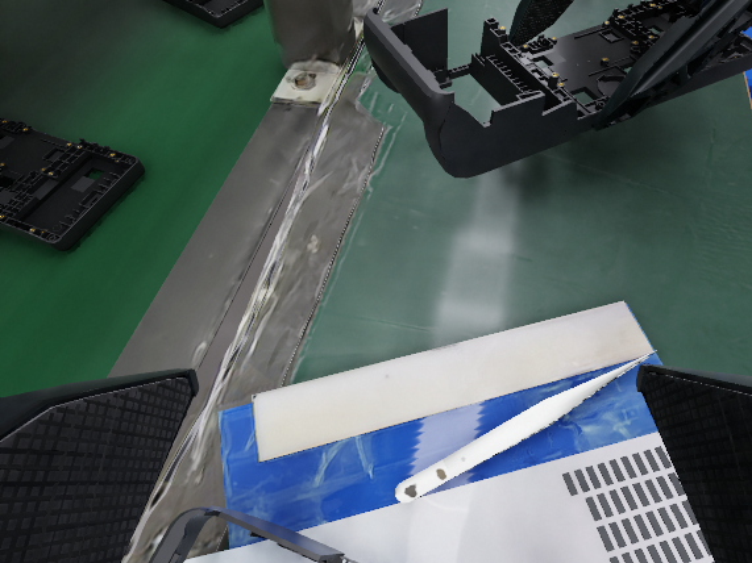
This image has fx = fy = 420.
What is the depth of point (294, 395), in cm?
19.9
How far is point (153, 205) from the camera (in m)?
0.268
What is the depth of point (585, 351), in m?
0.209
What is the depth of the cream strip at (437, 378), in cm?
20.3
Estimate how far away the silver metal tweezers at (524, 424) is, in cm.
18.8
